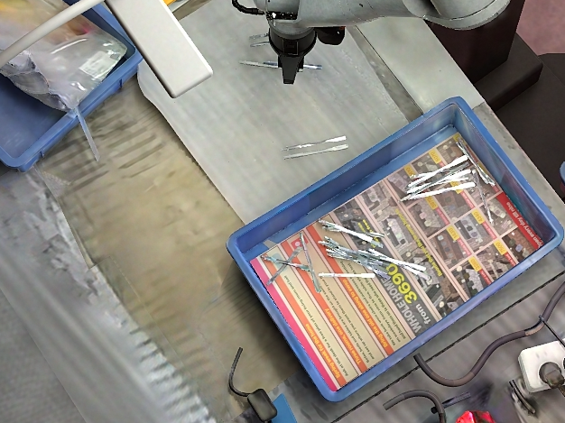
To fit around the blue crate at (x=412, y=144), the fingers should spread 0.29 m.
At its longest, the blue crate at (x=412, y=144) measures roughly 0.44 m.
Along the camera's viewing axis, the blue crate at (x=412, y=144) is 2.40 m out.
Looking through the camera, the cable at (x=480, y=361) is about 2.26 m away.
